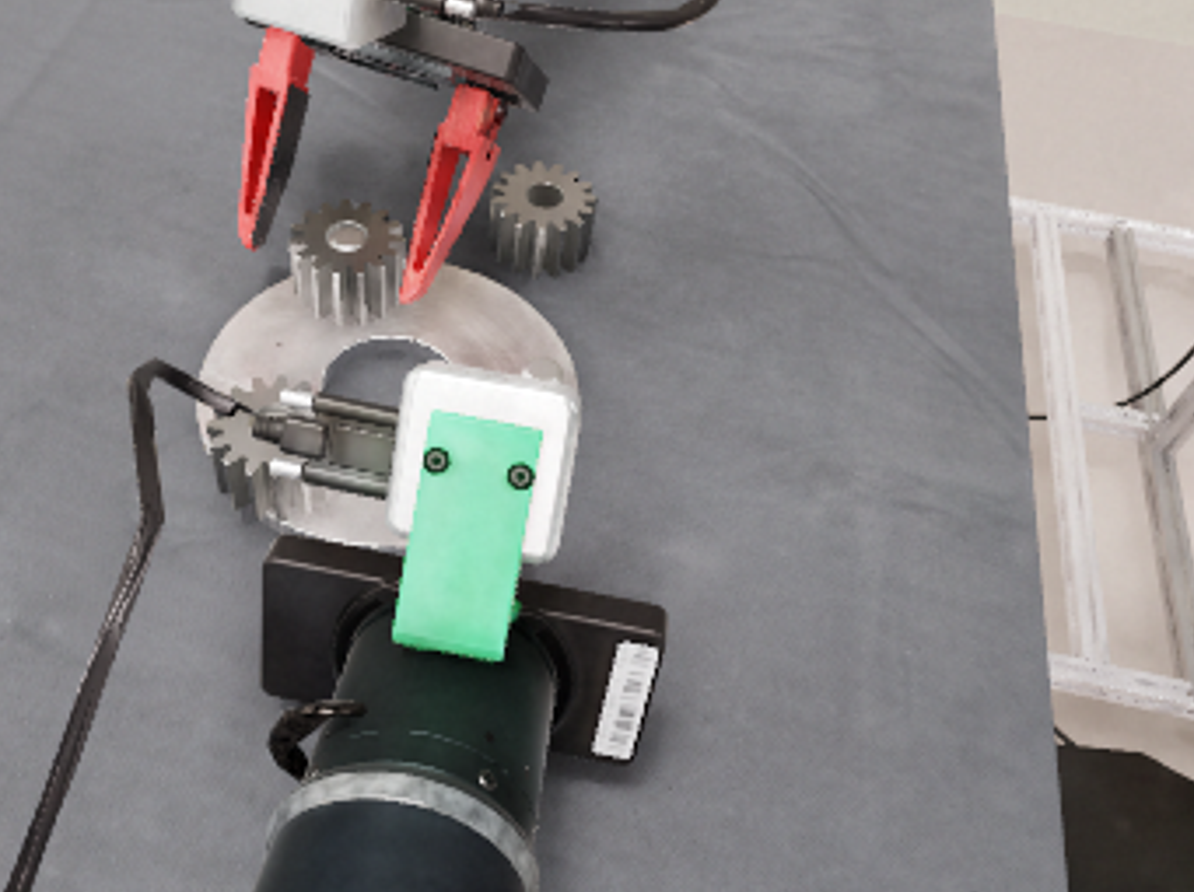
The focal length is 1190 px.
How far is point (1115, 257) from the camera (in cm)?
173.8
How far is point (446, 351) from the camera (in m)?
0.443
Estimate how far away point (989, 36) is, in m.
0.610
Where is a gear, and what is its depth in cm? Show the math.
Location: (358, 292)
Edge pixels: (348, 199), (348, 314)
Apparent size = 314 - 199 = 115 px
Actual size ≈ 4.4 cm
Distance = focal length · actual size / apparent size = 1190 · 4.4 / 115 = 45.5 cm
